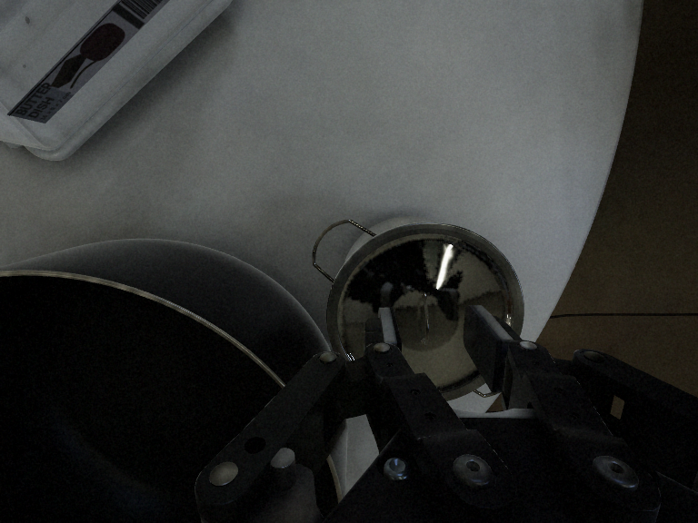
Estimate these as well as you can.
When you look at this photo, can you tell me which of the two, the spot at [214, 228] or the tall small steel pot @ [416, 227], is positioned farther away from the camera that took it? Answer in a sentence. For the spot at [214, 228] versus the tall small steel pot @ [416, 227], the deeper object is the spot at [214, 228].
how far away is the translucent plastic tray @ [198, 23] from the camera in this shot
I need it in m. Answer in a sentence. Seen from the camera, the translucent plastic tray @ [198, 23] lies at a depth of 0.183 metres.
Distance of the spot at [264, 173] from the lens? I need it in m. Answer in a sentence. Measured from the camera, the spot at [264, 173] is 0.223 metres away.
How much more depth does the spot at [609, 180] have than the spot at [293, 348]? I need it in m. Answer in a sentence. Subtracting the depth of the spot at [293, 348] from that of the spot at [609, 180] gives 0.752 metres.
